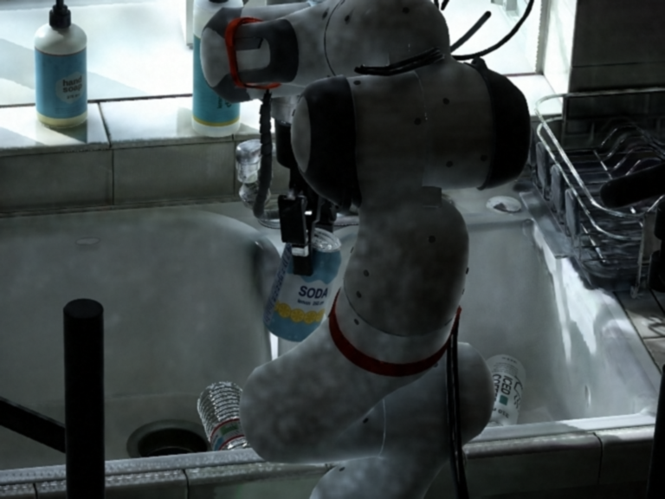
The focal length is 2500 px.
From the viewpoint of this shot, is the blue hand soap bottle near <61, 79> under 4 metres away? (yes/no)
Yes.
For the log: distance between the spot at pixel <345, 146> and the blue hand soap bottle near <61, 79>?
0.98 metres.
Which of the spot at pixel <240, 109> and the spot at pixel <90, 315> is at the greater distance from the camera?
The spot at pixel <240, 109>.
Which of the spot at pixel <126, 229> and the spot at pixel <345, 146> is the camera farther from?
The spot at pixel <126, 229>.
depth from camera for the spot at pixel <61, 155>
3.11 metres.
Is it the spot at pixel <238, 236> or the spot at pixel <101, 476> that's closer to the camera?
The spot at pixel <101, 476>.
